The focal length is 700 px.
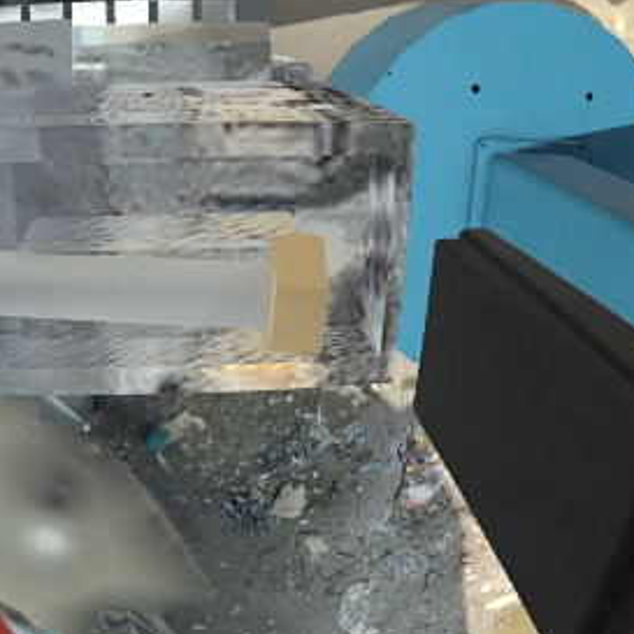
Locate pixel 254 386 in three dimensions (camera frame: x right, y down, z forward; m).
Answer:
(-0.009, 0.010, 0.099)

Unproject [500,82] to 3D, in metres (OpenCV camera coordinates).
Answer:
(0.254, -0.303, 0.880)

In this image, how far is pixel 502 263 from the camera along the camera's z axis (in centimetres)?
6.8

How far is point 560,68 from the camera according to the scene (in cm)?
89.0

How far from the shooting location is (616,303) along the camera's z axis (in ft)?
2.145

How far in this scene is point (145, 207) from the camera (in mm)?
96

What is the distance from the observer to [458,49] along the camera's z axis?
849 millimetres

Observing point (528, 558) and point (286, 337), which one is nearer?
point (528, 558)

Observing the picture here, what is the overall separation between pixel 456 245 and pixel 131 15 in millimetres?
120

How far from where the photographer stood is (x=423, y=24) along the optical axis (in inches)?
34.37

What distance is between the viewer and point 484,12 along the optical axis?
0.836 meters

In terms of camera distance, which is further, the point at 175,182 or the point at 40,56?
the point at 40,56

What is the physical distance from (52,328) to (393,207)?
0.156 ft

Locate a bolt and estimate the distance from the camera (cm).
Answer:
(186,300), 8.0 cm

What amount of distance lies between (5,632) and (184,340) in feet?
1.395

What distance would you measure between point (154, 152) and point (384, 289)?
0.037 meters

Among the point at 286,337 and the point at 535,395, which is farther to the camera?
the point at 286,337

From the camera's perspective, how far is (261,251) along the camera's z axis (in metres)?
0.086
